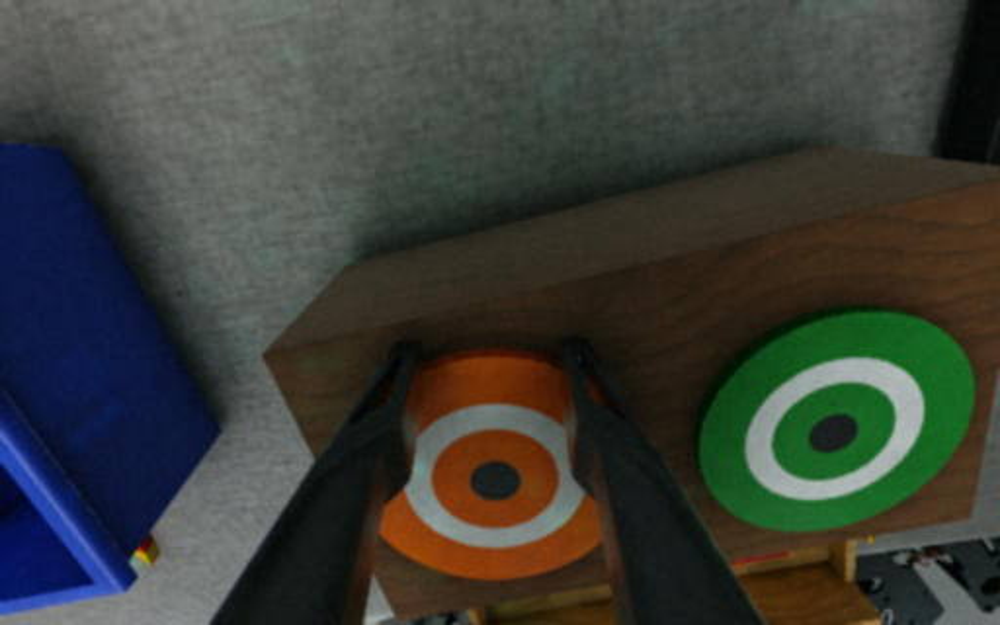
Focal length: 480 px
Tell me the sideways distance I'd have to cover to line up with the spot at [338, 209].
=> Maybe 5.0 cm to the left.
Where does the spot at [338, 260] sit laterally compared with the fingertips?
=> 5.2 cm to the left to line up with the spot at [338, 260].
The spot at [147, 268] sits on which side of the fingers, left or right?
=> Left, that's it.
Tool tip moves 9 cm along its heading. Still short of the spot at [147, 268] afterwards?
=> No.
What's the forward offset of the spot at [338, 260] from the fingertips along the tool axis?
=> 6.2 cm.
